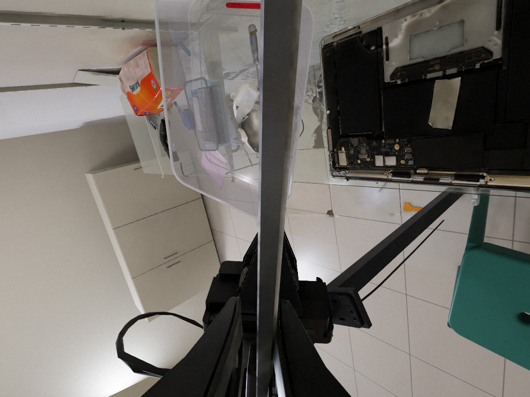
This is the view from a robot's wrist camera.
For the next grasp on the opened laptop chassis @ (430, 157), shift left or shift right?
right
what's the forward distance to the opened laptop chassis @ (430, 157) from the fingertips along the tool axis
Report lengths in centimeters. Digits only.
26.3
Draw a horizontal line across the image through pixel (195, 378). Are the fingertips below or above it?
above
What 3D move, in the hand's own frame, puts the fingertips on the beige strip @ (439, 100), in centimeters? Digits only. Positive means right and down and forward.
(19.6, -5.2, 26.5)
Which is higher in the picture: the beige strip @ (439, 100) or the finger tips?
the beige strip @ (439, 100)
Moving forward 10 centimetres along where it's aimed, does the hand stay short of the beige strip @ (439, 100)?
yes
